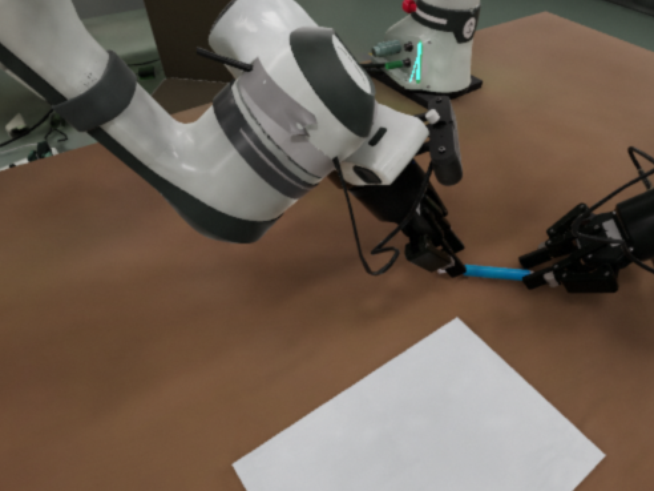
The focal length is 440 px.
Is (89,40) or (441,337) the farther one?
(441,337)

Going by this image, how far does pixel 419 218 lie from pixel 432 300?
0.12 meters

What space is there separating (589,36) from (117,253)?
4.191 feet

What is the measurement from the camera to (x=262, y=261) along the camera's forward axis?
597 mm

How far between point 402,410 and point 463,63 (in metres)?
0.71

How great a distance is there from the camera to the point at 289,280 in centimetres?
57.3

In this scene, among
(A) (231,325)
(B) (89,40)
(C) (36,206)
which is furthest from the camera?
(C) (36,206)

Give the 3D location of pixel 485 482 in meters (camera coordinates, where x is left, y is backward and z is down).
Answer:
(-0.149, -0.380, 0.222)

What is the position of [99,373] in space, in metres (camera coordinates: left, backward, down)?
(0.237, -0.482, 0.136)

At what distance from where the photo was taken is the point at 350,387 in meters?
0.46

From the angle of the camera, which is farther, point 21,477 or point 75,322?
point 75,322

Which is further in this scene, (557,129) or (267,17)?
(557,129)

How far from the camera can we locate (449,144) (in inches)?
16.04

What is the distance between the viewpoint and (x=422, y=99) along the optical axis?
2.942ft

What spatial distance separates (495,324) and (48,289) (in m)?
0.54

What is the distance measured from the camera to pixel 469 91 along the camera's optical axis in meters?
0.95

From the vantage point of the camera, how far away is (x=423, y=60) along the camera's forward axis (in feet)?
2.87

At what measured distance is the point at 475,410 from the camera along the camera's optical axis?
0.43 meters

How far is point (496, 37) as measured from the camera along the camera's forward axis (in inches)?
46.06

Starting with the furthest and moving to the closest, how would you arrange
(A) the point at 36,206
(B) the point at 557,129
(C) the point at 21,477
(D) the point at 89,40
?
(B) the point at 557,129, (A) the point at 36,206, (C) the point at 21,477, (D) the point at 89,40

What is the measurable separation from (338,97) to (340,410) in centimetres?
29.5

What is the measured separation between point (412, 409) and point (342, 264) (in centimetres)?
22.1

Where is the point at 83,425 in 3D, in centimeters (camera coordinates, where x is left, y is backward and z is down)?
(23.4, -44.1, 17.6)
